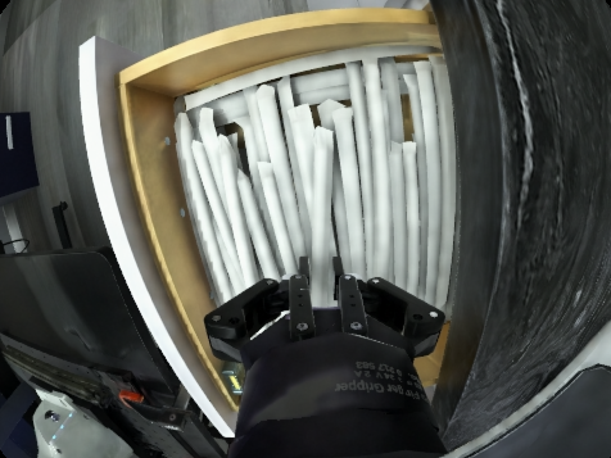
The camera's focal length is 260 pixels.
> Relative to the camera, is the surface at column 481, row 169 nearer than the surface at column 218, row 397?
Yes
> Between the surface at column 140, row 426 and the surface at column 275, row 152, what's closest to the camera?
The surface at column 275, row 152
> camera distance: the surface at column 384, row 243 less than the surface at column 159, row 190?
No
